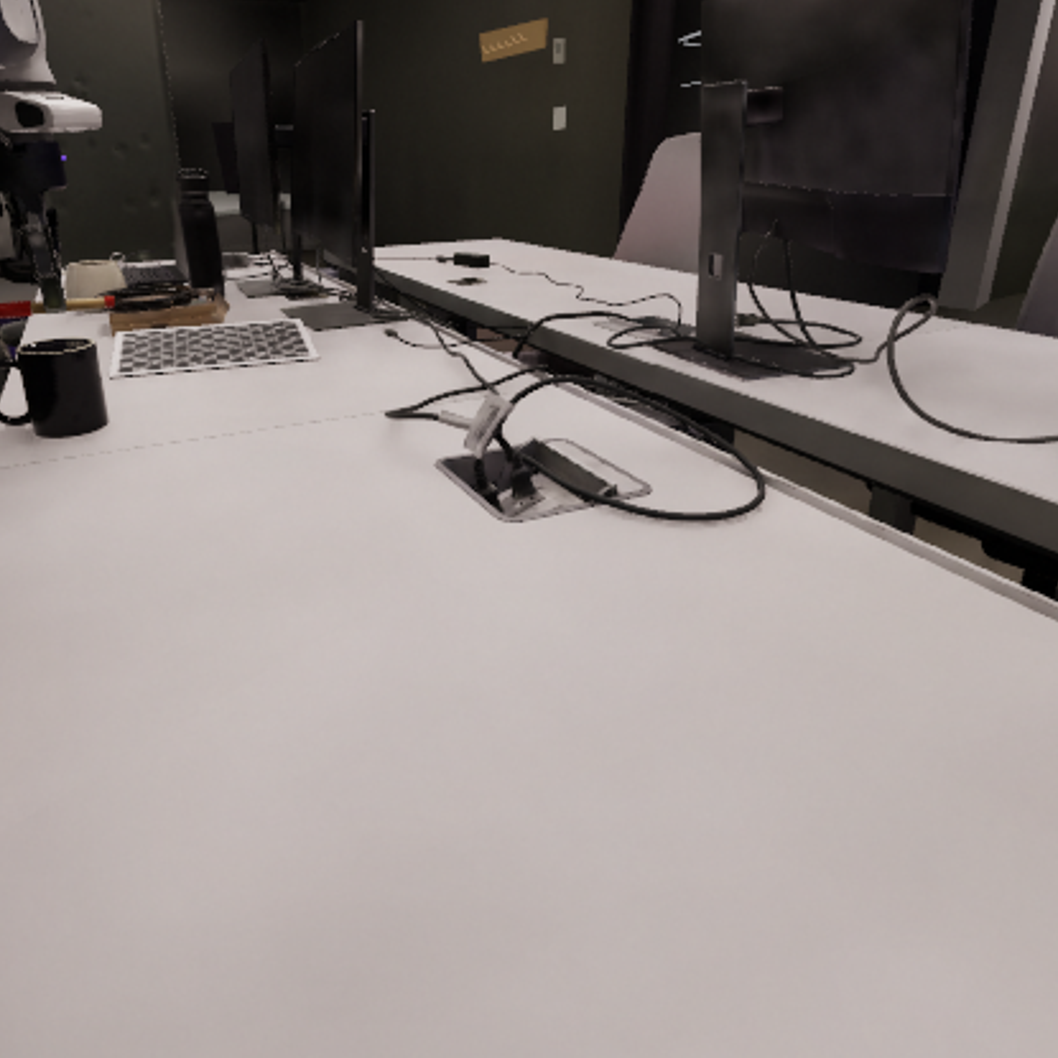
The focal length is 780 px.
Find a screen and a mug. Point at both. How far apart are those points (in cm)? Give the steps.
Screen: pixel (258, 161), depth: about 161.6 cm
Mug: pixel (57, 376), depth: about 85.1 cm
Difference in the image plane: about 50.8 cm
Depth difference = 161.6 - 85.1 = 76.5 cm
Straight-line distance = sqrt(difference in the image plane^2 + depth difference^2) = sqrt(50.8^2 + 76.5^2) = 91.8 cm
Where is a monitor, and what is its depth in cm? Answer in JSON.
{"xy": [794, 59], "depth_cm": 96.7}
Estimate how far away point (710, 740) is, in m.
0.406
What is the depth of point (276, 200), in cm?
149.9
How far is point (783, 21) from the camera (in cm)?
98.6
